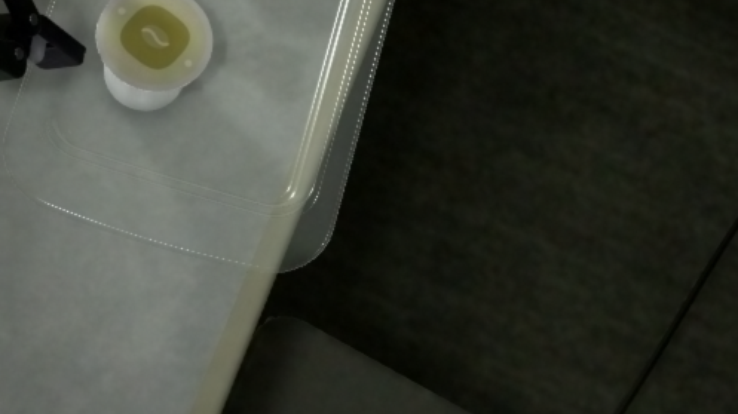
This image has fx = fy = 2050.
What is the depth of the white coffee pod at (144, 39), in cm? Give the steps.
Physical span ~ 5.0 cm
Edges: (108, 3), (188, 82)
Apparent span = sqrt((188 - 108)**2 + (82 - 3)**2) = 112 px
Distance from the camera = focal length * physical span / apparent span = 2050 * 5.0 / 112 = 91.5 cm
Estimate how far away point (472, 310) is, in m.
1.733
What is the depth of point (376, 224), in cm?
173.9
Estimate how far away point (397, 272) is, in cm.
172.8
